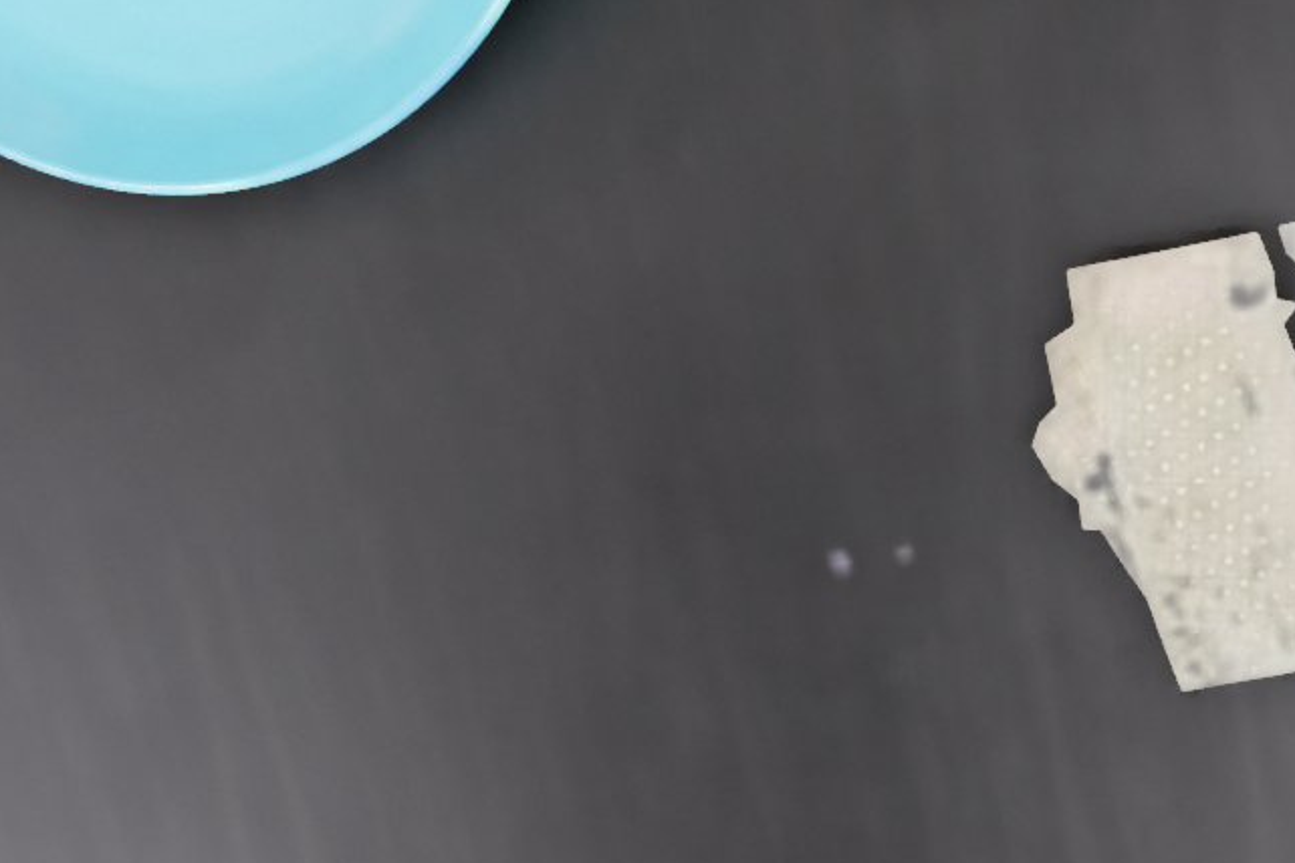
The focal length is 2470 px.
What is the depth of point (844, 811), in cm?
29.0
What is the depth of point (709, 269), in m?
0.275
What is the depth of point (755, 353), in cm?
27.6
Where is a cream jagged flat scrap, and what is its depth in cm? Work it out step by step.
Location: (1197, 416)
Edges: (1152, 252), (1240, 681)
Size in the image = √((1240 - 1152)² + (681 - 252)²) = 438 px
Actual size ≈ 4.8 cm
Distance = focal length · actual size / size in the image = 2470 · 4.8 / 438 = 27.1 cm
